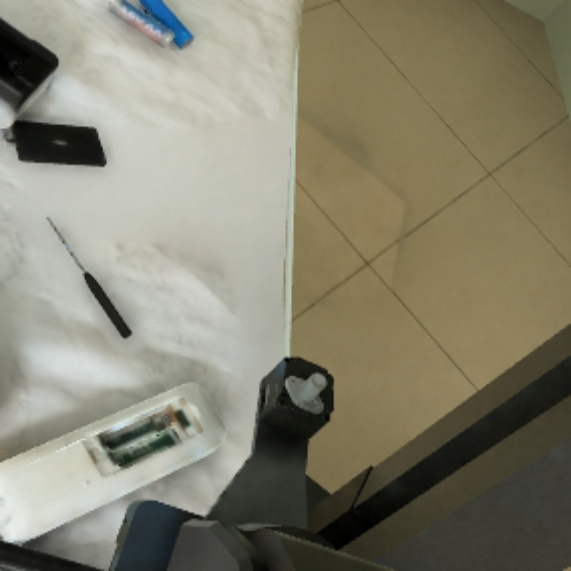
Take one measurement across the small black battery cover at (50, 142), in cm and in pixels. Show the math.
Real span ~ 6.3 cm
Edge pixels: (2, 140), (102, 146)
Span in the image = sqrt((102 - 2)**2 + (146 - 140)**2) = 100 px
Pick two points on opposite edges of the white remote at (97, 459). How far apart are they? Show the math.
Real span ~ 4.1 cm
Edge pixels: (82, 426), (116, 498)
Span in the image = sqrt((116 - 82)**2 + (498 - 426)**2) = 80 px
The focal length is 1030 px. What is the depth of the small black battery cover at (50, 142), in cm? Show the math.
Depth = focal length * real span / span in the image = 1030 * 6.3 / 100 = 64.9 cm
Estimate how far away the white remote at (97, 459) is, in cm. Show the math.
Depth = focal length * real span / span in the image = 1030 * 4.1 / 80 = 52.8 cm
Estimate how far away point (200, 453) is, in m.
0.56
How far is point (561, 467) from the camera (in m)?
0.60
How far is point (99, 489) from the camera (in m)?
0.51
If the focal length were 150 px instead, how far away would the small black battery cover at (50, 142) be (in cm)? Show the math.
Depth = focal length * real span / span in the image = 150 * 6.3 / 100 = 9.4 cm
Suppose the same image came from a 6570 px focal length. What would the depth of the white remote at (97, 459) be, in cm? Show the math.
Depth = focal length * real span / span in the image = 6570 * 4.1 / 80 = 336.7 cm
